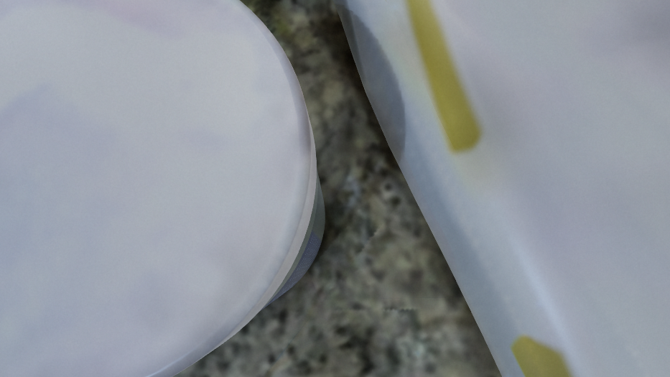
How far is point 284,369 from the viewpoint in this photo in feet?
0.389

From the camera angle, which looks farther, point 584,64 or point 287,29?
point 287,29

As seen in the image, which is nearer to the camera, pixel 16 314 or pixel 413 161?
pixel 16 314

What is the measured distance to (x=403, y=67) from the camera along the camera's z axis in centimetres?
8.7

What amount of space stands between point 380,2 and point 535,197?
0.060m

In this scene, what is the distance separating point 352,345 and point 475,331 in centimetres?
4.2

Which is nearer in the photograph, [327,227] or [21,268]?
[21,268]

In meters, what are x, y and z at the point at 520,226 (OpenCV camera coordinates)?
(0.040, 0.008, 0.075)

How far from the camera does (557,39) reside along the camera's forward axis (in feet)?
0.252

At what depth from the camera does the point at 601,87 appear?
75mm

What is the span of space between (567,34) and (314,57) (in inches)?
3.56

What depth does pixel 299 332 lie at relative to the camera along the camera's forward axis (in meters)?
0.121

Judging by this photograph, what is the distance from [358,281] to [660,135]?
8.9 cm

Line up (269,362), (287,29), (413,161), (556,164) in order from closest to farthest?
(556,164) → (413,161) → (269,362) → (287,29)

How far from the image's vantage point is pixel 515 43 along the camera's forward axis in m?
0.078

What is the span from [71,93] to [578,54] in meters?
0.096

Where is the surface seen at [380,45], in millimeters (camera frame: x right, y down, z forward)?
(12, -38, 92)

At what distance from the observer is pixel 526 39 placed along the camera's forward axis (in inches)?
3.06

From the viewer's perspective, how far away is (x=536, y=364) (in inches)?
2.99

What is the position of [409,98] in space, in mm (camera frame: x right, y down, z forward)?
(19, -23, 88)

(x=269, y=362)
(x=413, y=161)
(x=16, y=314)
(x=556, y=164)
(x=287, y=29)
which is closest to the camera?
(x=16, y=314)

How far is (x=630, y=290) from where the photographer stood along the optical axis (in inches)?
2.71
